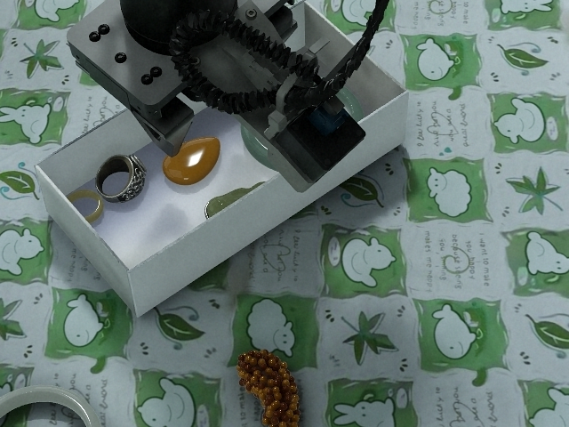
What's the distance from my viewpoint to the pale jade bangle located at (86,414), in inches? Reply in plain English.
I'd say 28.9 in.

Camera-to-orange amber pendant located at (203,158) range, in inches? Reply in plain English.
32.4 in.

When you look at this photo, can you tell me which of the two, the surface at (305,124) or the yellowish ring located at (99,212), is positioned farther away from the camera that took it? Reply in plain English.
The yellowish ring located at (99,212) is deeper.

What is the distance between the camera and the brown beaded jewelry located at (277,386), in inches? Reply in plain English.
The depth is 29.0 in.

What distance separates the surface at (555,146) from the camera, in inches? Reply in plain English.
The depth is 32.8 in.

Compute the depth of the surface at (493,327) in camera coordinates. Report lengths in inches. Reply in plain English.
Close to 30.1 in.

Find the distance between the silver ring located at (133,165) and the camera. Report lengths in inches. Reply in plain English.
32.1 in, roughly.

